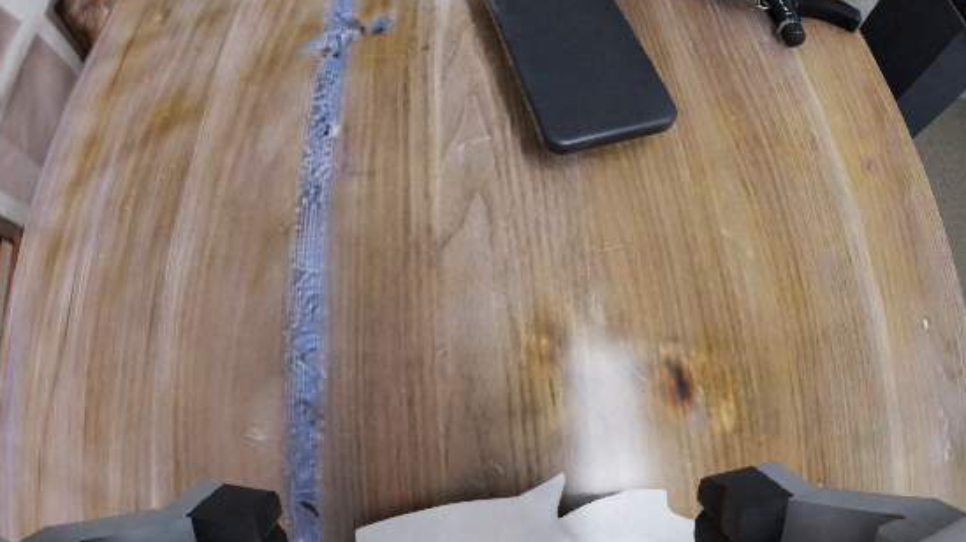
How far in the gripper's pointing direction does the black hand grip exerciser lie beyond the fingertips?
A. 0.24 m B. 0.12 m C. 0.34 m D. 0.17 m
A
Estimate the left/right move needed to align the gripper with the black phone.
A. 0.04 m to the right B. 0.04 m to the left
A
Horizontal and vertical move so the jaws point at the black hand grip exerciser?
A. 0.25 m to the right; 0.24 m down B. 0.25 m to the left; 0.24 m down C. 0.25 m to the right; 0.24 m up D. 0.25 m to the left; 0.24 m up
C
Which is closest to the pincers, the surface at (264, 69) or the surface at (210, 432)?
A. the surface at (210, 432) B. the surface at (264, 69)
A
Quick one: in the hand's frame, is the black phone up or down from the tool line, and how far?
A. 0.18 m down B. 0.18 m up
B
how much to nudge the hand left or right for the surface at (243, 463)
A. 0.13 m to the right B. 0.13 m to the left
B
